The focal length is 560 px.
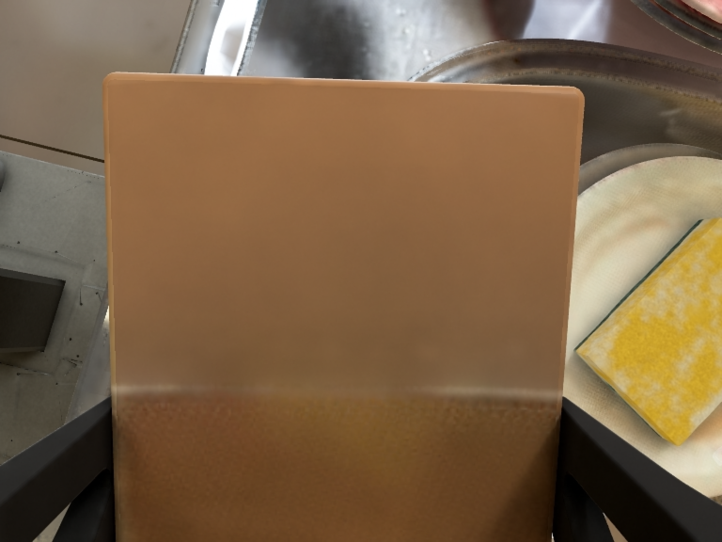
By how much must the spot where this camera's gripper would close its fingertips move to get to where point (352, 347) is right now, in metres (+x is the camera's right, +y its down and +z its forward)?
(0.003, -0.016, -0.014)

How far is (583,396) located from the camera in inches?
12.92

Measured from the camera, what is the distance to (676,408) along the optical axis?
1.023ft

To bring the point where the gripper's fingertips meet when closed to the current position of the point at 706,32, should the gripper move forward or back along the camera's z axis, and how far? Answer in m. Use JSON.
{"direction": "forward", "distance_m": 0.131}

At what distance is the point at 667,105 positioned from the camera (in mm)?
316

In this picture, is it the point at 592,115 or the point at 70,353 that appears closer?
the point at 592,115

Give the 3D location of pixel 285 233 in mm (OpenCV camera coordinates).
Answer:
(-13, -6, 98)

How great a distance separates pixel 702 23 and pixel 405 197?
224mm

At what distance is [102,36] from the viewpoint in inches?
49.51

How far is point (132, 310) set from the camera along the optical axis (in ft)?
0.33

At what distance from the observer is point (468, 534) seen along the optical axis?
106 millimetres

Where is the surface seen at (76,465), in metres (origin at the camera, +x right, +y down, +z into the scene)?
(-0.046, 0.031, 0.090)

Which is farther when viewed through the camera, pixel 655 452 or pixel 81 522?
pixel 655 452

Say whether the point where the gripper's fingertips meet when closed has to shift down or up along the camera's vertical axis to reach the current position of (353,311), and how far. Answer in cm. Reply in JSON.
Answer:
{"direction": "up", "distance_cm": 2.3}

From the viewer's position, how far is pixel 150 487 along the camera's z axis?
4.07 inches

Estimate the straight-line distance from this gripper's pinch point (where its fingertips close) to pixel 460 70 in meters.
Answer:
0.24

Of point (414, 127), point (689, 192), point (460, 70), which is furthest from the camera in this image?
point (689, 192)

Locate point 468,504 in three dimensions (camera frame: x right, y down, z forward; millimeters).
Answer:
(20, 44, 105)

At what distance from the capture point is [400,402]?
10.2cm

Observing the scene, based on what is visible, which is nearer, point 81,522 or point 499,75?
point 81,522

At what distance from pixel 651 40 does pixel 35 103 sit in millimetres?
1301

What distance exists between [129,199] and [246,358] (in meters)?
0.03

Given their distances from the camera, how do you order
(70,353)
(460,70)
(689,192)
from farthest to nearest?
(70,353) > (689,192) > (460,70)

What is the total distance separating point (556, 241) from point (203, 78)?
0.220ft

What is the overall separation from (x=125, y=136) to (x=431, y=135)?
5.2cm

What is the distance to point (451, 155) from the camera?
0.318 ft

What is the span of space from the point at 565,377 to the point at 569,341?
2.1cm
